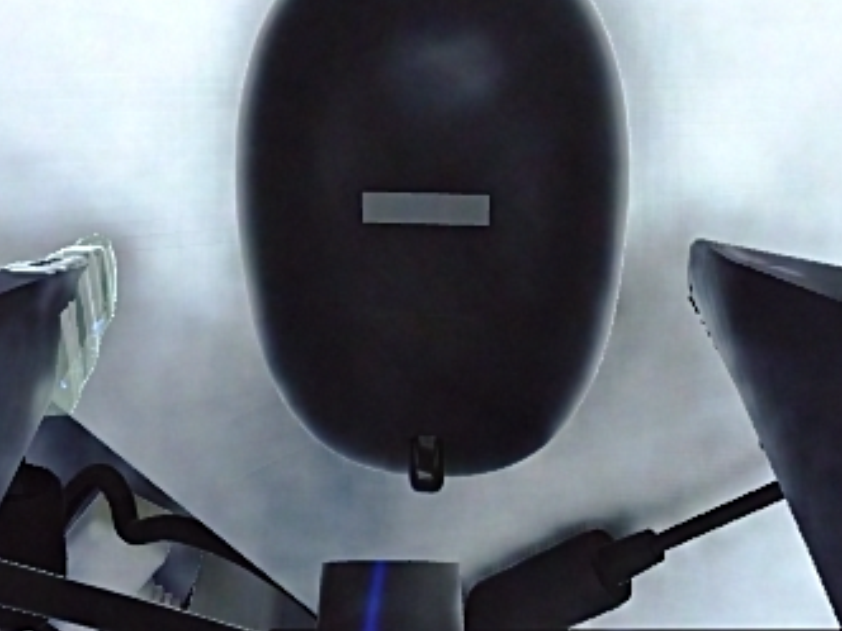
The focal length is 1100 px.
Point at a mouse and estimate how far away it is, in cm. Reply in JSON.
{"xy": [455, 97], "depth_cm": 14.4}
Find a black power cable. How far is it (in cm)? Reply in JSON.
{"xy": [594, 558], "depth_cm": 22.2}
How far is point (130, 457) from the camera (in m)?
0.229
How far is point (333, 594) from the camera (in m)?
0.073
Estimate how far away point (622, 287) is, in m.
0.200
